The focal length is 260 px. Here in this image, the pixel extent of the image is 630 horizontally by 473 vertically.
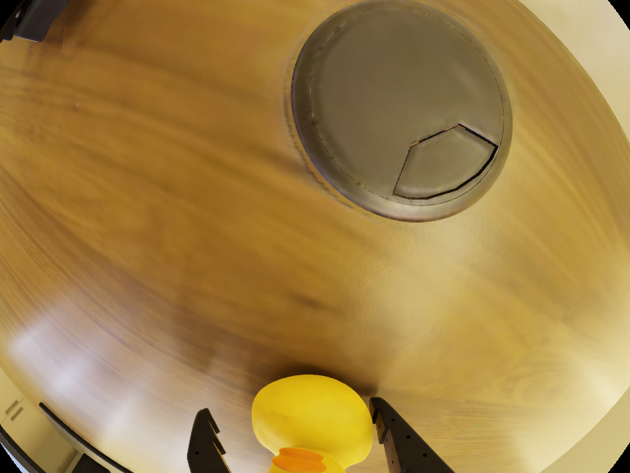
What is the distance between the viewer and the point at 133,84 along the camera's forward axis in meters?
0.063

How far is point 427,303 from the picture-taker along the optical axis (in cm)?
8.2

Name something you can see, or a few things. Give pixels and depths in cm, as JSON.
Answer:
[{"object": "yellow duck toy", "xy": [284, 414], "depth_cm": 7.3}, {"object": "cable grommet cover", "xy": [344, 126], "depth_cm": 6.5}]

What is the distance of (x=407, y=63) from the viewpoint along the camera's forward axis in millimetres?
58

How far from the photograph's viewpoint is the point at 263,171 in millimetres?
72

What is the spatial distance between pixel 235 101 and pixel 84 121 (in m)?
0.069

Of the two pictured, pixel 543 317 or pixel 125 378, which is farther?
pixel 125 378

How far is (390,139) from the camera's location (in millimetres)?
65

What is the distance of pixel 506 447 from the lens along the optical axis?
12.4 cm

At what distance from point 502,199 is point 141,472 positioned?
1.519 feet

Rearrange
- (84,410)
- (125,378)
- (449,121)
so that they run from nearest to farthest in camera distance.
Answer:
(449,121), (125,378), (84,410)

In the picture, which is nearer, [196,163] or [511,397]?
[196,163]

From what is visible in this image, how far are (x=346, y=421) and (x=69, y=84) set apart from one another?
6.84 inches

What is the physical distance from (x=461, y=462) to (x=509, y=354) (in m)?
0.134

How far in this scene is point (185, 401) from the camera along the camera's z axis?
0.108 metres

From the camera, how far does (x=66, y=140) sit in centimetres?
6.9

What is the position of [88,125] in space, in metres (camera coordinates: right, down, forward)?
(-0.089, -0.044, 0.068)

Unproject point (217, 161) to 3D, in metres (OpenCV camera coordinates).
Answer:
(-0.029, -0.022, 0.071)
